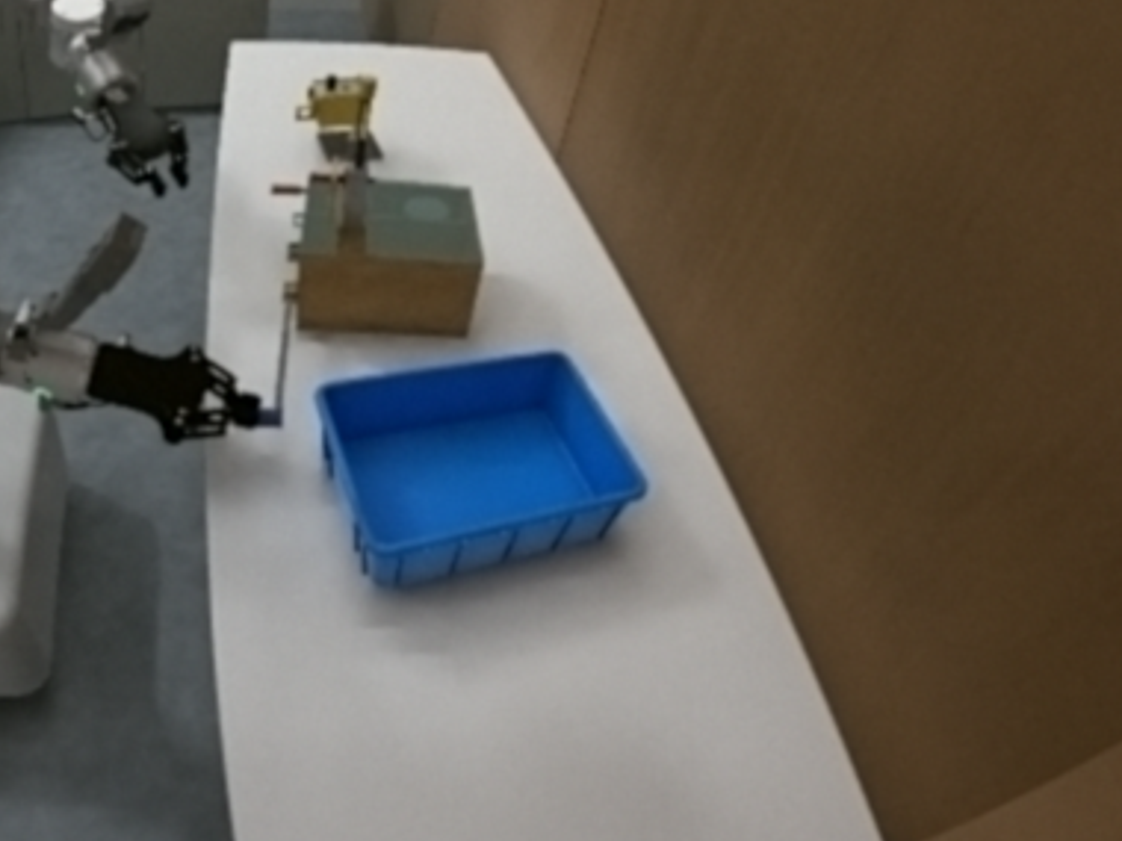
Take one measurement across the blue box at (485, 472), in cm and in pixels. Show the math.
Real size ≈ 18.1 cm
Opposite edges: (460, 360), (505, 560)
Size in the image = √((505 - 460)² + (560 - 360)²) = 205 px
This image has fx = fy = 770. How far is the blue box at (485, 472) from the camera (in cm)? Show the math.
Depth = focal length · real size / size in the image = 770 · 18.1 / 205 = 68.0 cm
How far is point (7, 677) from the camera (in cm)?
91.5
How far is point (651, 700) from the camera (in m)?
0.586
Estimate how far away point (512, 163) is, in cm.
106.0
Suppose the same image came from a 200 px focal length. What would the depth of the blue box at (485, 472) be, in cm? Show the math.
Depth = focal length · real size / size in the image = 200 · 18.1 / 205 = 17.7 cm
